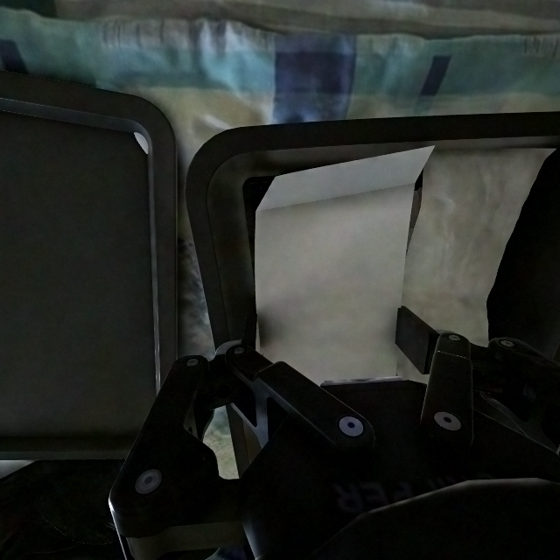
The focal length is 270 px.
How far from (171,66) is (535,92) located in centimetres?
27.1

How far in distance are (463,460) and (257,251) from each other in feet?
0.367

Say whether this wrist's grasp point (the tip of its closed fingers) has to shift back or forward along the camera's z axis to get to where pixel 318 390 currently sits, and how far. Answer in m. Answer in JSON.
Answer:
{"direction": "back", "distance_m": 0.089}

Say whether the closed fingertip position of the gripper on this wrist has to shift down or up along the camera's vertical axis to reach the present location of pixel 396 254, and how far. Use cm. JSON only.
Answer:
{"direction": "up", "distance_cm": 3.8}

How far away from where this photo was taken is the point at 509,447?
0.230 ft

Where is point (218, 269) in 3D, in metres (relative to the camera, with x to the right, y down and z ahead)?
(-0.034, -0.005, 0.147)

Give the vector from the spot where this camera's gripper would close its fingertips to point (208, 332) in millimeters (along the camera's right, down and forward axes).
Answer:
(-103, 32, 117)

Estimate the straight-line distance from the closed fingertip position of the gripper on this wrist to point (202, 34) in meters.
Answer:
0.206

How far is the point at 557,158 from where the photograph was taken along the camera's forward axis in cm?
17.2

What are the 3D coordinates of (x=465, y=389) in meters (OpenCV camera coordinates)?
(0.055, 0.033, 0.081)

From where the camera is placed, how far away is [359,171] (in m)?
0.125

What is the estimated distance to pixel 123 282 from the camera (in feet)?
0.814

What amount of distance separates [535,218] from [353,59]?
0.173 metres

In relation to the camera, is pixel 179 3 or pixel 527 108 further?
pixel 527 108

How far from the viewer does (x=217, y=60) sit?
7.37 inches

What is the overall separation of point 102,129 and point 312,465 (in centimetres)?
25.1

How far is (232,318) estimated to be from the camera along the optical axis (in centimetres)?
17.4

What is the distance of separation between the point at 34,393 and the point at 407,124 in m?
0.404

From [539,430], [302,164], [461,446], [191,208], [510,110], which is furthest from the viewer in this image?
[510,110]

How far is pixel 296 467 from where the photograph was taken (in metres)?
0.067

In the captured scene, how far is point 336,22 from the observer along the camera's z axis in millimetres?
188

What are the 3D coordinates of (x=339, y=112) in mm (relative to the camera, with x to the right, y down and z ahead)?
(46, -128, 207)

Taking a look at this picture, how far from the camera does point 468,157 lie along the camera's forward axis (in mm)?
156

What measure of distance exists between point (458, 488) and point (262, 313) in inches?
4.77

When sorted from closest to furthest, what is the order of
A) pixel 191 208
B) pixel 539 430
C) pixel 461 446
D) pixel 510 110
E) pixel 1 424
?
pixel 461 446, pixel 539 430, pixel 191 208, pixel 510 110, pixel 1 424

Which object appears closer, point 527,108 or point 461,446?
point 461,446

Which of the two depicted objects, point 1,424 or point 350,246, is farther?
point 1,424
